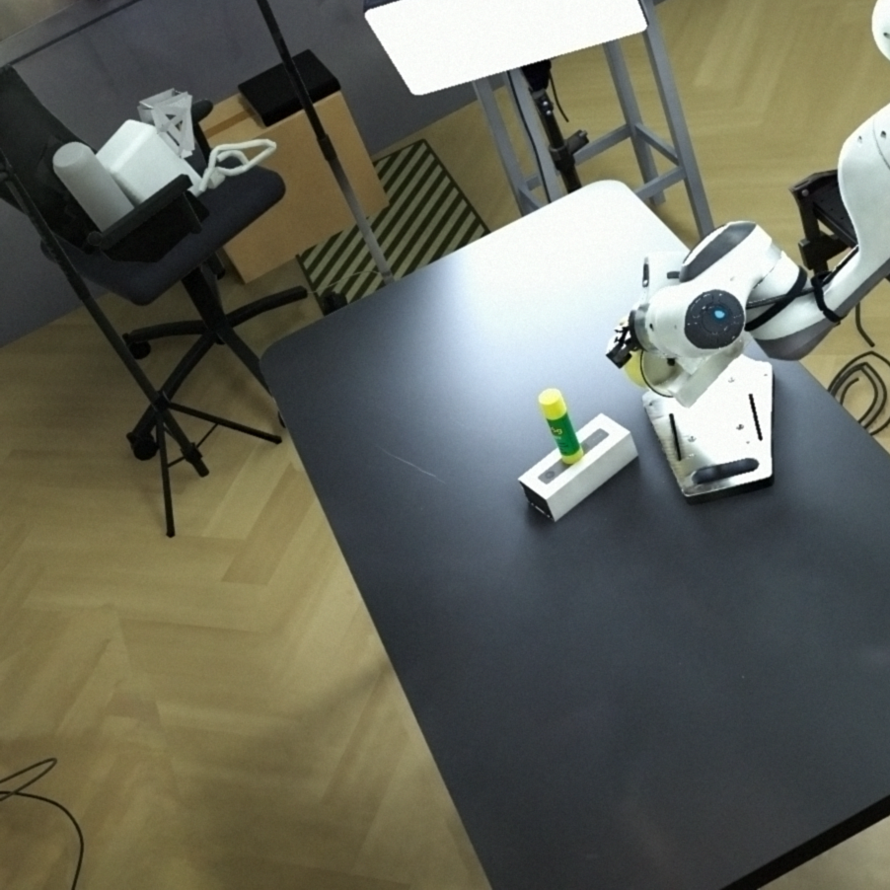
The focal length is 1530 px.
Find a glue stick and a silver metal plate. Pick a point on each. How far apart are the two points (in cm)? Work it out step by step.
Glue stick: pixel (560, 432), depth: about 204.5 cm
Silver metal plate: pixel (723, 433), depth: about 207.4 cm
Gap in the image plane: about 22.1 cm
Depth gap = 207.4 - 204.5 = 2.9 cm
Total distance = sqrt(gap in the image plane^2 + depth gap^2) = sqrt(22.1^2 + 2.9^2) = 22.3 cm
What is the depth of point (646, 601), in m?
1.93
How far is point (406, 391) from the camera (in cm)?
238.7
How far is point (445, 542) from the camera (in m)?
2.11
